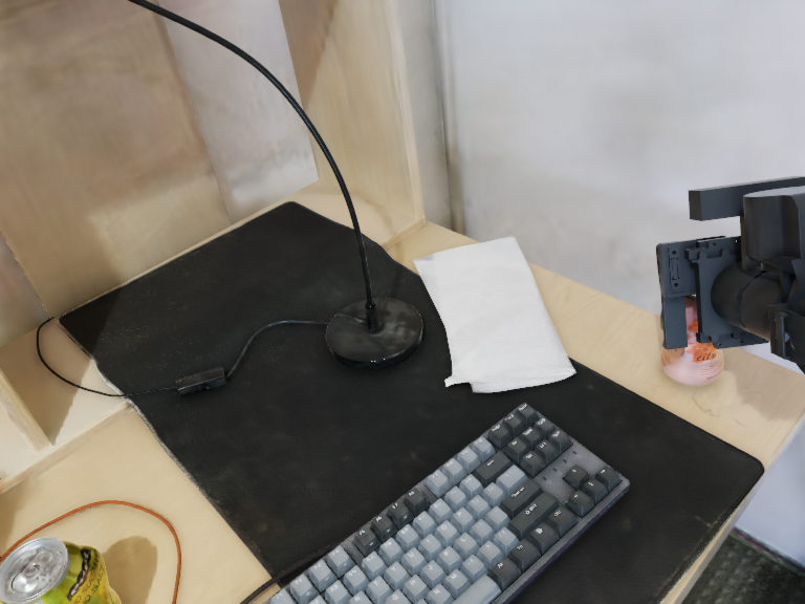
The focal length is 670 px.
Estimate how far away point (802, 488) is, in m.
1.23
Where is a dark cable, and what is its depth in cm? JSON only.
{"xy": [311, 556], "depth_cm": 61.4}
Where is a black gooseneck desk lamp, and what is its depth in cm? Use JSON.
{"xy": [368, 335], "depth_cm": 82.9}
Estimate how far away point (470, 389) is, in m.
0.76
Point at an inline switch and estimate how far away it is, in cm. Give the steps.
Position in the image: (186, 388)
Edge pixels: (177, 389), (224, 375)
Size in the image = √((224 − 177)² + (389 − 375)²) = 49 px
Physical size ≈ 5.5 cm
Distance from the camera = focal length × physical size / size in the image = 670 × 5.5 / 49 = 75.2 cm
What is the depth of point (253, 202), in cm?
115.9
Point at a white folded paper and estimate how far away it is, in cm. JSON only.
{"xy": [496, 284], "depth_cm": 90.1}
